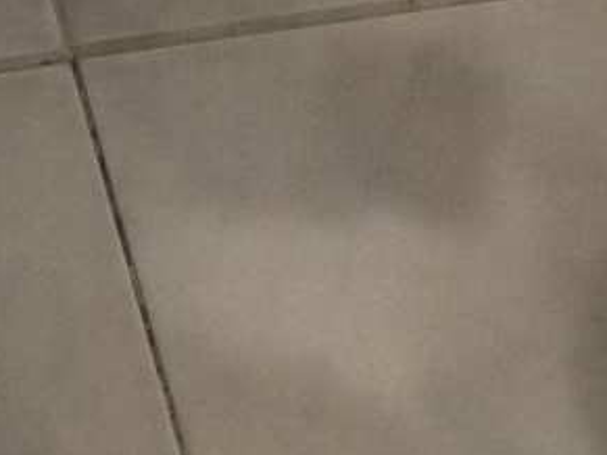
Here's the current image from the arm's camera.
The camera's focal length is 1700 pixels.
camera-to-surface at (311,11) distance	31 cm
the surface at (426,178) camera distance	32 cm
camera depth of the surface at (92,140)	34 cm
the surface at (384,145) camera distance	32 cm
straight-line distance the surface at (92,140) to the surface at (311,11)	5 cm
